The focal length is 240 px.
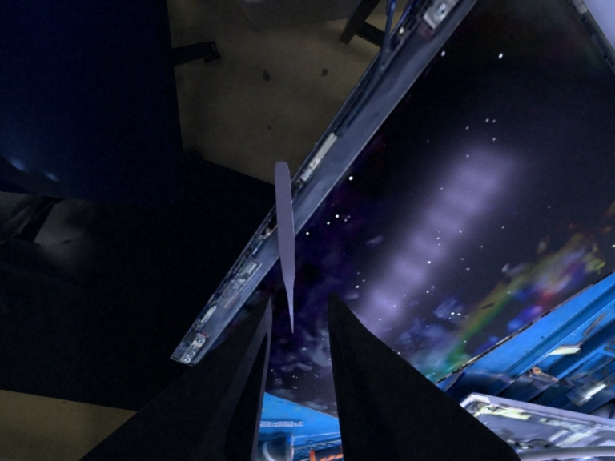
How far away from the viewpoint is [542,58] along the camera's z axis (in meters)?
0.10

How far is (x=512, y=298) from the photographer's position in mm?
170

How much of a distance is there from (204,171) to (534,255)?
0.94m

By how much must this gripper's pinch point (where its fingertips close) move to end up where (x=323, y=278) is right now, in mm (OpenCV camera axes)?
(14, -3, 47)

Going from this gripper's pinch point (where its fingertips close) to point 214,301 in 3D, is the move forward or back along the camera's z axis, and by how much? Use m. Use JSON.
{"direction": "forward", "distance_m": 0.056}

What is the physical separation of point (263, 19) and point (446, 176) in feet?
2.30

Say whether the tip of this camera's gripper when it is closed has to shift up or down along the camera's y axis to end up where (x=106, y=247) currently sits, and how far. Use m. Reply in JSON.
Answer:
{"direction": "down", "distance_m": 0.040}

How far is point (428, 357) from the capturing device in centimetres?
20.0

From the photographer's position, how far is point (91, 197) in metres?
0.52

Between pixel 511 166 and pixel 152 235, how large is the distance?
1.17 metres

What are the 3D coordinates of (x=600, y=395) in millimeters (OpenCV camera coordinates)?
(303, 171, 248)

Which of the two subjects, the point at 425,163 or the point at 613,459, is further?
the point at 613,459

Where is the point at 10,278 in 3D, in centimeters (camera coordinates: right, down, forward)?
(-136.3, 21.8, 109.8)

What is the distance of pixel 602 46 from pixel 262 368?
201 mm

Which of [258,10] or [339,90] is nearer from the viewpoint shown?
[258,10]

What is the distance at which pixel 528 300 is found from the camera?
0.17 metres

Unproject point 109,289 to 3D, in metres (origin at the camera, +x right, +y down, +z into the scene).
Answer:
(-0.943, 0.280, 1.140)

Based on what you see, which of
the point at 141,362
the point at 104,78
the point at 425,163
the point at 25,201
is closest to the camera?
the point at 425,163

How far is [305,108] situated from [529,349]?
81.2cm

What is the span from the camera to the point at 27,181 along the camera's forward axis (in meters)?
0.49

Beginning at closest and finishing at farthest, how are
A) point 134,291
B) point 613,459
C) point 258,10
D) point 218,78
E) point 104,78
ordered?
point 613,459
point 104,78
point 258,10
point 218,78
point 134,291

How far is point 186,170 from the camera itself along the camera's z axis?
34.95 inches

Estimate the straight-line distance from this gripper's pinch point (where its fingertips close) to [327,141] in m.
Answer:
0.08

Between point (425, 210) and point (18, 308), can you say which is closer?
point (425, 210)

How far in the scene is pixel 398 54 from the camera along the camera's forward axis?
4.15 inches

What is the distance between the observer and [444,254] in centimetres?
15.2

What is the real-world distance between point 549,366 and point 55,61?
2.594 ft
